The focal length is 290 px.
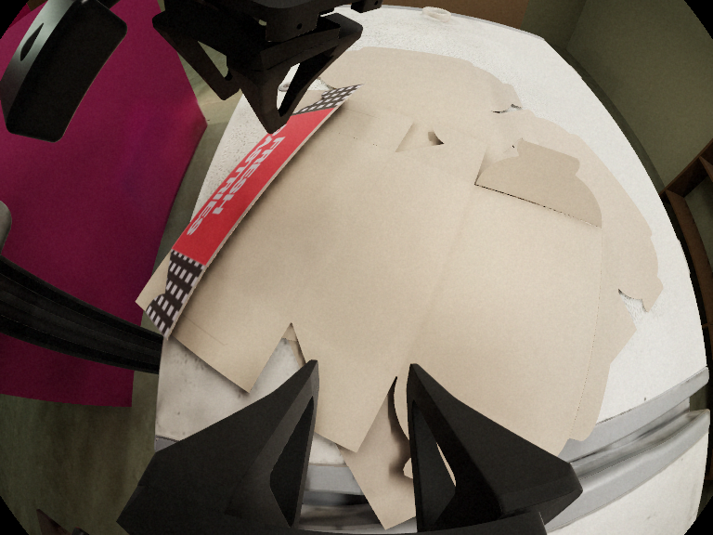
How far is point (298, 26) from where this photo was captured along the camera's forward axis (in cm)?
7.0

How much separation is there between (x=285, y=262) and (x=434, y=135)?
20.0 centimetres

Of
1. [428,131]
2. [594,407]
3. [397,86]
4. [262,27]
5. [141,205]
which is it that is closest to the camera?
[262,27]

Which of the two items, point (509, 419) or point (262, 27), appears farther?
point (509, 419)

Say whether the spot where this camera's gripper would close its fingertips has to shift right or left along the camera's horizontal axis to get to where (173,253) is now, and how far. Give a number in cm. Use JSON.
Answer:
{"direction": "left", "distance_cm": 15.8}

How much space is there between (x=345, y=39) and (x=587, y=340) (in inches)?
9.36

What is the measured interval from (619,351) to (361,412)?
0.789 ft

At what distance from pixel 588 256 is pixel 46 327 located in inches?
27.13

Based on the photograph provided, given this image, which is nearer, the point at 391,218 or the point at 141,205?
the point at 391,218

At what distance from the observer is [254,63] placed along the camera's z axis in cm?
7.9

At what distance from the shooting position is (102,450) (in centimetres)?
78.0

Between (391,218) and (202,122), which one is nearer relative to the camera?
(391,218)

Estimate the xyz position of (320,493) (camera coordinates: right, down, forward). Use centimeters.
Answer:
(-2.9, 18.3, 18.6)

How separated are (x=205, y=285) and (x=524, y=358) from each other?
0.238m

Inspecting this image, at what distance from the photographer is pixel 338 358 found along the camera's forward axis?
18.6 cm

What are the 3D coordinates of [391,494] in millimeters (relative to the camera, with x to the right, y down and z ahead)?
(23, 150, 152)

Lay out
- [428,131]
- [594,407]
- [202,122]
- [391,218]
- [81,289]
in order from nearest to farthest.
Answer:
[594,407] → [391,218] → [428,131] → [81,289] → [202,122]

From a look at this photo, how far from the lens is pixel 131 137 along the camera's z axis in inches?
35.06

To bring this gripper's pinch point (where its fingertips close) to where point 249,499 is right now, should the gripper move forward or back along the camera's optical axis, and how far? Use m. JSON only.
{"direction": "back", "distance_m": 0.072}

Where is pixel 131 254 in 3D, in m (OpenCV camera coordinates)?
(-0.959, -0.053, 0.984)

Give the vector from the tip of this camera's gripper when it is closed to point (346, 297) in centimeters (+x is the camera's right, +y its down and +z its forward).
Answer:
(-1.0, -2.1, 9.3)

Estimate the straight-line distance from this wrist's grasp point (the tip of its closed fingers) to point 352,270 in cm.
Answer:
10.9

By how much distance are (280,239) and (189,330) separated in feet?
0.328

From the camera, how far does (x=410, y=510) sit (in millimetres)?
146

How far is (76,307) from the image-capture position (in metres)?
0.324

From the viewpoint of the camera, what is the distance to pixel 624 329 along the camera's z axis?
0.191 metres

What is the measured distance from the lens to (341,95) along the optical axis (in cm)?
26.2
